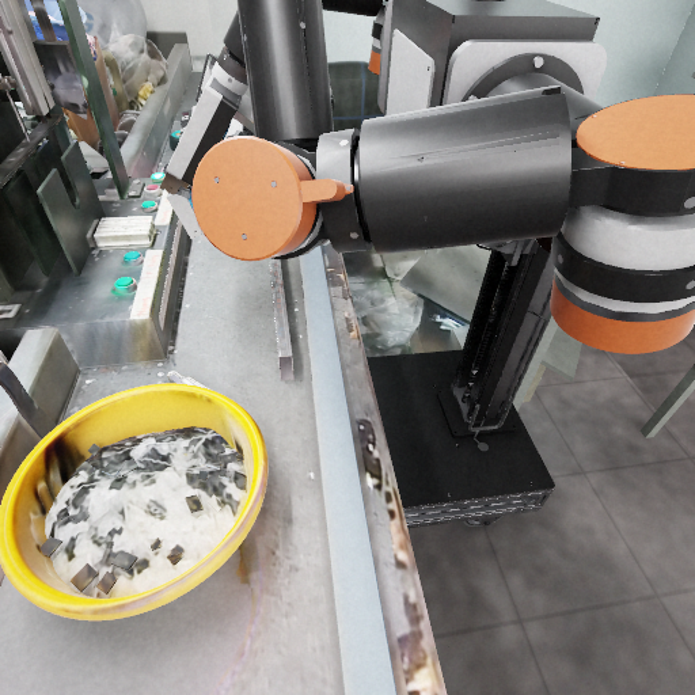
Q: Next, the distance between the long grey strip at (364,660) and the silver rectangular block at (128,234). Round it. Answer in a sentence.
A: distance from the long grey strip at (364,660) to the silver rectangular block at (128,234) is roughly 65 cm
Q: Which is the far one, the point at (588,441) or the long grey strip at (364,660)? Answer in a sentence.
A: In terms of distance to the camera, between the point at (588,441) and the long grey strip at (364,660) the larger belongs to the point at (588,441).
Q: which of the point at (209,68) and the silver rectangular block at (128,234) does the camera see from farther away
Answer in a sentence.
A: In terms of distance to the camera, between the point at (209,68) and the silver rectangular block at (128,234) the larger belongs to the silver rectangular block at (128,234).
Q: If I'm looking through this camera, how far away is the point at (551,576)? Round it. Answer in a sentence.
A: From where the picture was taken, the point at (551,576) is about 134 cm away.
